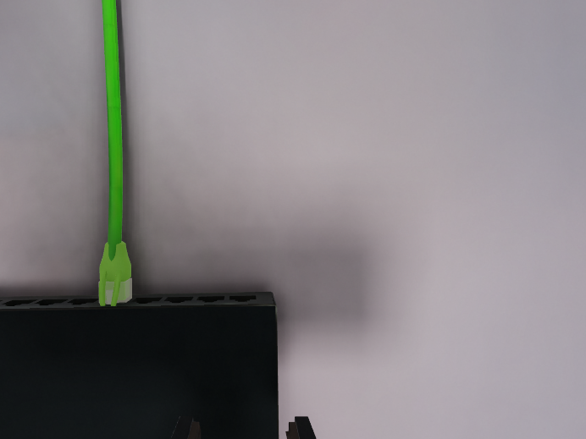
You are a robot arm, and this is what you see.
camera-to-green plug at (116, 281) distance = 0.130 m
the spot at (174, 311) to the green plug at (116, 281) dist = 0.028 m
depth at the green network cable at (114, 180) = 0.133 m
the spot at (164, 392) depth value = 0.133 m
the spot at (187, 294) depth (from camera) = 0.150 m
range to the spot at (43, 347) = 0.124 m
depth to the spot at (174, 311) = 0.131 m
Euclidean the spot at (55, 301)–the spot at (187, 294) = 0.060 m
